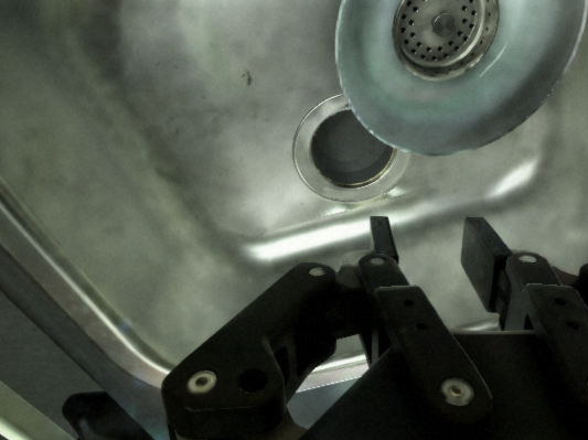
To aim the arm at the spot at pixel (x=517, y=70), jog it 11.1 cm to the right and 5.9 cm up.
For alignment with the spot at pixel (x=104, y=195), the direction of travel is left.
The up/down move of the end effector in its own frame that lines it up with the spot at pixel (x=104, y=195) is 3.1 cm down.
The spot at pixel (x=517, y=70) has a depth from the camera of 34.8 cm.
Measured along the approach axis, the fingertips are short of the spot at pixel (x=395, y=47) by 19.7 cm.
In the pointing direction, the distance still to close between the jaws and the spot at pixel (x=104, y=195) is 14.5 cm.
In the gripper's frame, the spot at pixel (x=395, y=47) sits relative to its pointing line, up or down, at 7.5 cm up.
